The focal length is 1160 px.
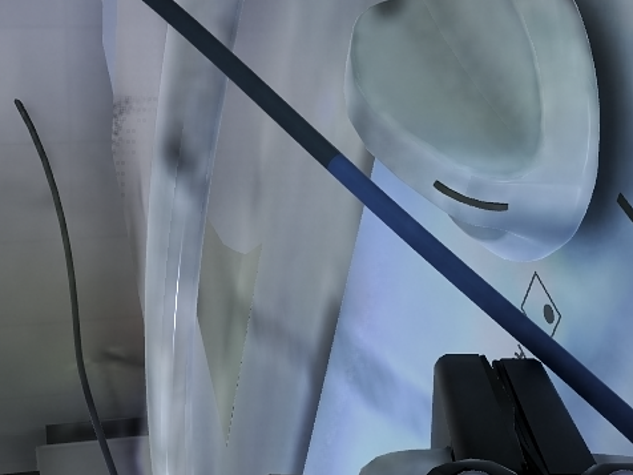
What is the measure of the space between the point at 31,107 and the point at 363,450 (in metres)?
1.002

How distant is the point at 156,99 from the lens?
2.196 feet

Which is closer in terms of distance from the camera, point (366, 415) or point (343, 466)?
point (366, 415)

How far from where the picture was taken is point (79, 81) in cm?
122.7

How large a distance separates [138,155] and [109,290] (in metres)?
0.737

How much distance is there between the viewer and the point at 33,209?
52.91 inches

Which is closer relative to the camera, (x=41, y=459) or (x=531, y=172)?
(x=531, y=172)

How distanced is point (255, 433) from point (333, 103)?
17.8 cm

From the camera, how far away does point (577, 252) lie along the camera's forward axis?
0.194m

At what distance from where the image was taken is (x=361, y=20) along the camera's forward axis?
20.0 centimetres

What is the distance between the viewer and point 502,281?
8.70 inches

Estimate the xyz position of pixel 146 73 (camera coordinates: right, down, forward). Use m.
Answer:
(-0.102, -0.098, 0.698)

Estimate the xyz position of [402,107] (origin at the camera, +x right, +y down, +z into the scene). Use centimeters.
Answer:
(1.4, -2.1, 18.5)

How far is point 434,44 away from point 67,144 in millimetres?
1130

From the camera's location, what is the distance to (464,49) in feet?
0.628

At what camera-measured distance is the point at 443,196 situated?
181 millimetres

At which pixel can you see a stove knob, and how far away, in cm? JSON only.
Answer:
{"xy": [513, 71], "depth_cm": 18.0}

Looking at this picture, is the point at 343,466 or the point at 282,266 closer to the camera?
the point at 343,466
